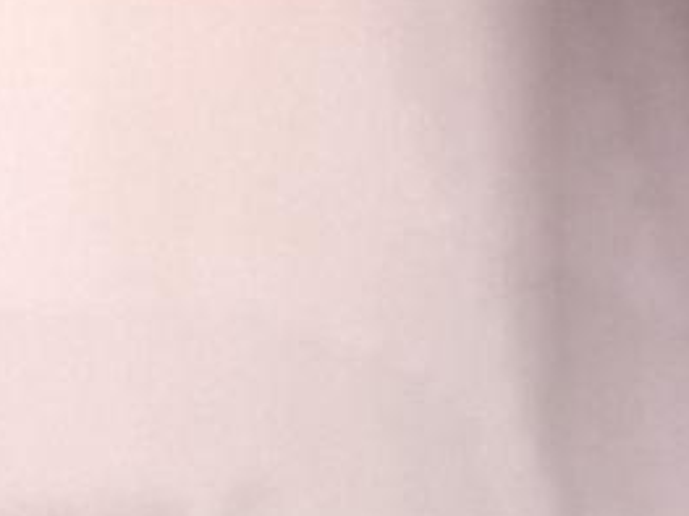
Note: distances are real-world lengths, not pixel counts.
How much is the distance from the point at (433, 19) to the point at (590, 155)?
0.6cm
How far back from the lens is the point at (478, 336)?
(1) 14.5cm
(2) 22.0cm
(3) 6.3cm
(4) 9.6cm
3
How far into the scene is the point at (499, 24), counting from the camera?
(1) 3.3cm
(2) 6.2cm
2
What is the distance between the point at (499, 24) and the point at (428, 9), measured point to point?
0.2cm
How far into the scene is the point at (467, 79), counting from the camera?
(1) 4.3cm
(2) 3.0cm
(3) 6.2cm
3
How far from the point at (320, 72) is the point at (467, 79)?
0.4cm
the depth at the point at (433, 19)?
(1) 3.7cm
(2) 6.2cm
2
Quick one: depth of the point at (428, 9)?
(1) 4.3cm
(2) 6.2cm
2
